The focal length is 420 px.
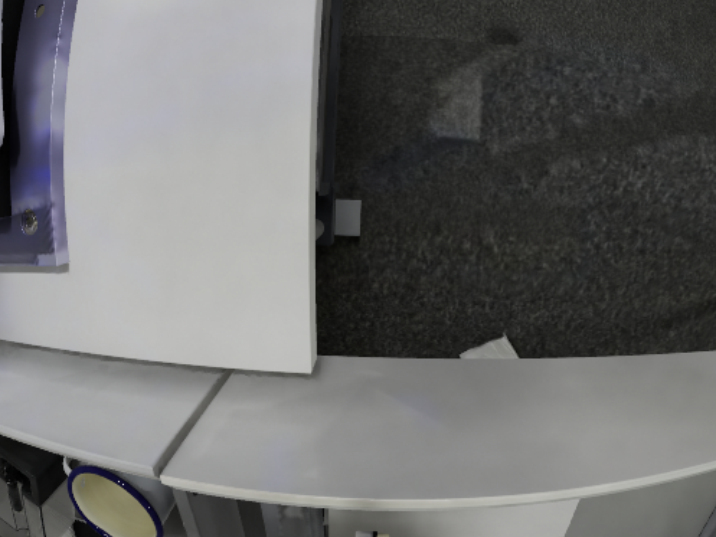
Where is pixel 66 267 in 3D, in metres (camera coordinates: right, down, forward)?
(-0.205, -0.003, 0.244)

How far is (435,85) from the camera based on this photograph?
89.8cm

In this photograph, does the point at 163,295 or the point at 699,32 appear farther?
the point at 699,32

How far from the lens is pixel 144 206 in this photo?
233 millimetres

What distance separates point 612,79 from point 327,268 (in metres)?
0.89

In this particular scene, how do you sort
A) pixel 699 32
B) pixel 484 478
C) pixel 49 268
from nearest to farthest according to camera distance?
pixel 484 478 → pixel 49 268 → pixel 699 32

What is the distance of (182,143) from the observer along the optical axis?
8.81 inches

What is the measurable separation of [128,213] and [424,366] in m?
0.23

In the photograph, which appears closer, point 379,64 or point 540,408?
point 540,408

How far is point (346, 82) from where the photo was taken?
0.91 meters

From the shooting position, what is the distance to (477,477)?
0.18 meters

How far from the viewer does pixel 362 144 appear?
3.075 feet

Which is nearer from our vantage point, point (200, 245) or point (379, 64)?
point (200, 245)

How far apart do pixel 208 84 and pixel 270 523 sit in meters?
0.29

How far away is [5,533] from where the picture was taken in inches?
12.73

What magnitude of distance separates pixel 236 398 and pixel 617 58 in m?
1.15

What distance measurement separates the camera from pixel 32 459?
280 millimetres

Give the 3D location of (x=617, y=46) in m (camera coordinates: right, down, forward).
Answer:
(0.666, -0.592, 0.835)

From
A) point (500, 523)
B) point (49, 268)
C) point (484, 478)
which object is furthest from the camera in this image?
point (500, 523)

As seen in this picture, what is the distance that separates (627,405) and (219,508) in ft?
1.11

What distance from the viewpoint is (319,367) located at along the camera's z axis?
301 millimetres

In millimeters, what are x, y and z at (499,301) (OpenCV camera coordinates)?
(351, 81, 994)

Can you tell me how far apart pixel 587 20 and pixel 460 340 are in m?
0.91
